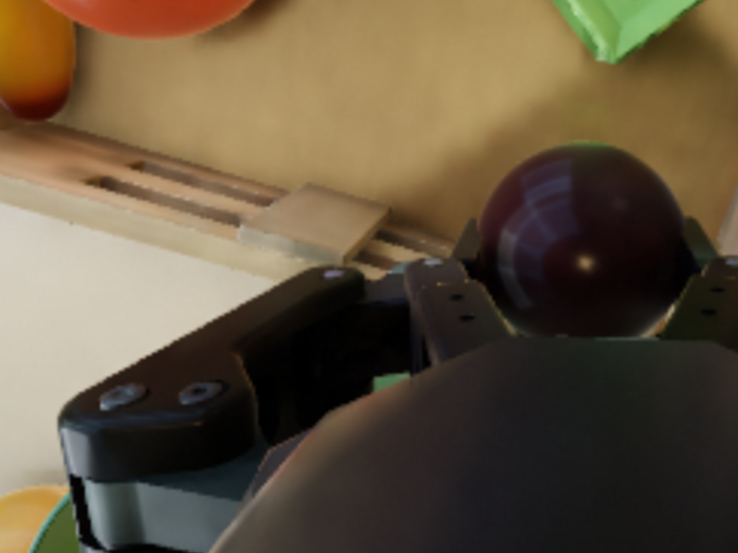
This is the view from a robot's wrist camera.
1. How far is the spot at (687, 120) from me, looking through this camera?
21.0 centimetres
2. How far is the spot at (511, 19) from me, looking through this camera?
21.6 centimetres
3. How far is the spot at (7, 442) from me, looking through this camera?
34.3 centimetres
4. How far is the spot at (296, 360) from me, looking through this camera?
14.6 centimetres
